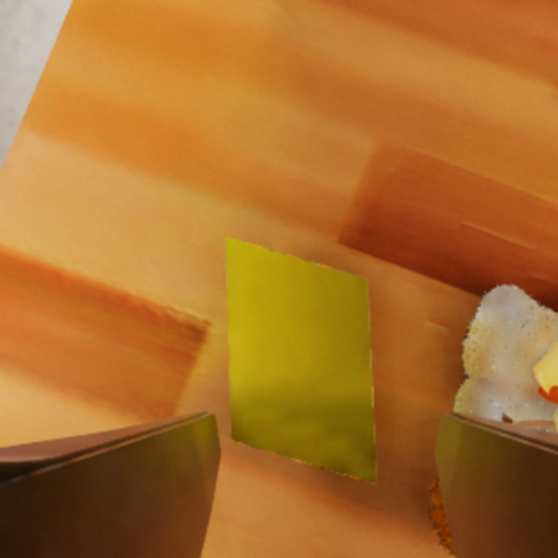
Find the real distance, not the image one, between the yellow block near (325,320) and the spot at (0,241). In cm, please. Format: JSON
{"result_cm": 9.5}
What's the camera's distance to the spot at (0,241) in cm? Format: JSON
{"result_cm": 16.6}
Of the spot at (406,553) and the yellow block near (325,320), which has the smaller depth? Format: JSON
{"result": "yellow block near (325,320)"}
distance from camera to the spot at (220,490) in cm? Format: JSON
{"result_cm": 15.3}
Along the viewing direction, how far away is the spot at (397,406) in cm? Format: JSON
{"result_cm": 15.3}
Give me the range from the camera to the spot at (422,35). In cm, please. Format: JSON
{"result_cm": 16.8}
which is nearer, the spot at (176,423) or the spot at (20,409)
Format: JSON
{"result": "spot at (176,423)"}
